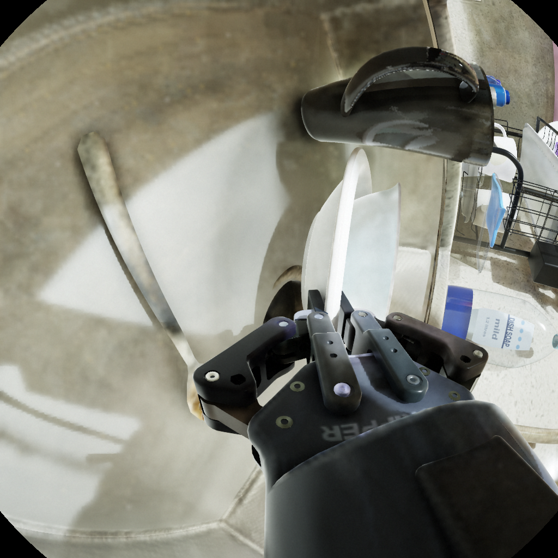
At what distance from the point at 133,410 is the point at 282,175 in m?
0.202

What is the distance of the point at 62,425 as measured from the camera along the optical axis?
77 millimetres

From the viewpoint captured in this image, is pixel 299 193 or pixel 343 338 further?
pixel 299 193

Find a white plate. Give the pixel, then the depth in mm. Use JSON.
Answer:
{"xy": [323, 250], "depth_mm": 162}

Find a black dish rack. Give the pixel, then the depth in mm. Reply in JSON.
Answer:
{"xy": [548, 268], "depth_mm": 290}

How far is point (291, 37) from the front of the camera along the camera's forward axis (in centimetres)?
15.8

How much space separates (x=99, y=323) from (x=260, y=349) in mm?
78

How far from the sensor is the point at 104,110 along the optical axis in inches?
2.93

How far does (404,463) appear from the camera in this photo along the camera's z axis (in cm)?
3.0

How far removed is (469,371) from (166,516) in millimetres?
259

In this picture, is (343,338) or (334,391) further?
(343,338)

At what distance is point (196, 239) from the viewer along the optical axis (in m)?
0.139

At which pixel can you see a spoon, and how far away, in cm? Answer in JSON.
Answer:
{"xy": [108, 196], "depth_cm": 8.3}

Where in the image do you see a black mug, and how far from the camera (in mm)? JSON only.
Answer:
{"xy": [448, 89], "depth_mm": 105}

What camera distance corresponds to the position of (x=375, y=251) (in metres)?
0.186

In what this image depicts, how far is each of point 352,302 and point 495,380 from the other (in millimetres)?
360

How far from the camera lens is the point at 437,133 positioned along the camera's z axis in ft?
0.430

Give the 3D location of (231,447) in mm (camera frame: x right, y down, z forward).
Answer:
(-46, 165, 205)

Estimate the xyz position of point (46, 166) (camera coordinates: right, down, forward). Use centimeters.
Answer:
(-9.3, -4.5, 6.1)

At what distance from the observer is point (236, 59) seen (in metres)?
0.122

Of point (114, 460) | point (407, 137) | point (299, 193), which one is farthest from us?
point (299, 193)
